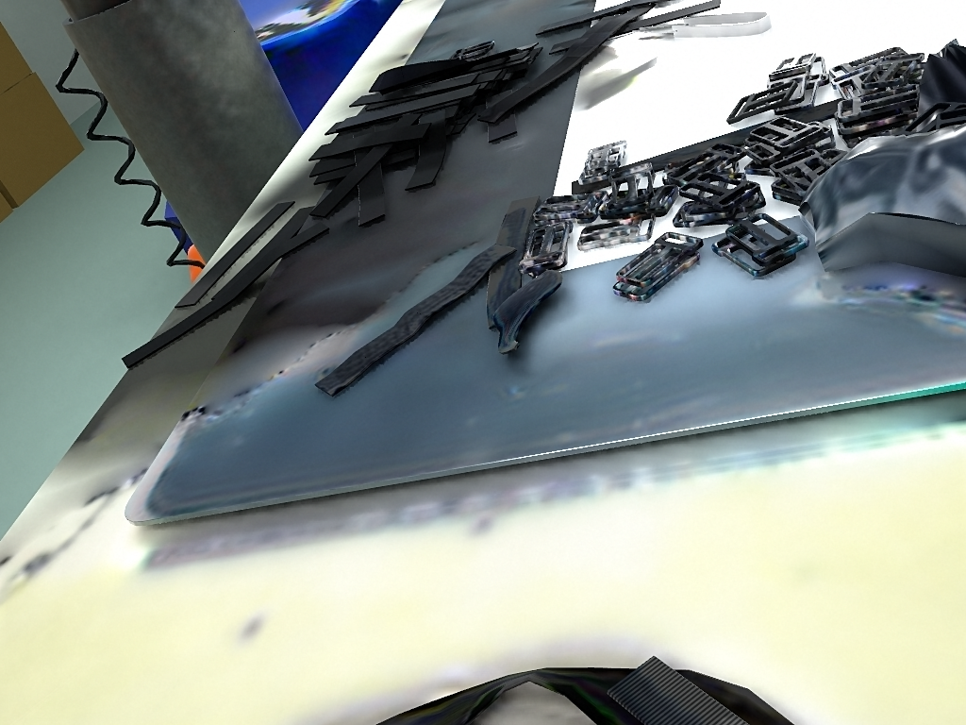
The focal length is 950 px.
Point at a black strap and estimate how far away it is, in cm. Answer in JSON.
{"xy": [369, 353], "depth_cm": 42.8}
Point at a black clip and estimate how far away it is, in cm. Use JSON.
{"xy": [683, 252], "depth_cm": 39.5}
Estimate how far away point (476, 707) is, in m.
0.260
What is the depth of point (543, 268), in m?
0.426
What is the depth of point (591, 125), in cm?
55.8
